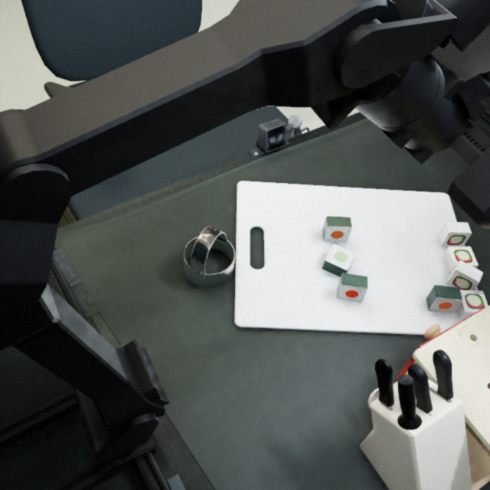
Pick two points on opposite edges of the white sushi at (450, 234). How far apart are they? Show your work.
True span: about 4.7 cm
Opposite edges: (438, 234), (470, 234)
Span in the image = 470 - 438 = 32 px
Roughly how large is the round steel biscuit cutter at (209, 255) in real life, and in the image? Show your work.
True span: about 8.9 cm
Opposite edges: (209, 226), (209, 287)
Span in the image = 287 - 226 = 61 px
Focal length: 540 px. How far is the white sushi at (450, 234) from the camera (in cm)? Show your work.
Distance = focal length * true span / span in the image = 540 * 4.7 / 32 = 79.3 cm
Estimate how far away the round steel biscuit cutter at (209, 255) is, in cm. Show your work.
Distance = focal length * true span / span in the image = 540 * 8.9 / 61 = 78.8 cm
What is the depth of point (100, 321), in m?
0.739
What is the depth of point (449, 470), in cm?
58.5
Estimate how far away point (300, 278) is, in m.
0.799
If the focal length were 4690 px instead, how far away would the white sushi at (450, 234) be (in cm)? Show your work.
Distance = focal length * true span / span in the image = 4690 * 4.7 / 32 = 688.8 cm
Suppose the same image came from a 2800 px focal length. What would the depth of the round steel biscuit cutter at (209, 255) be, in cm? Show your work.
Distance = focal length * true span / span in the image = 2800 * 8.9 / 61 = 408.5 cm
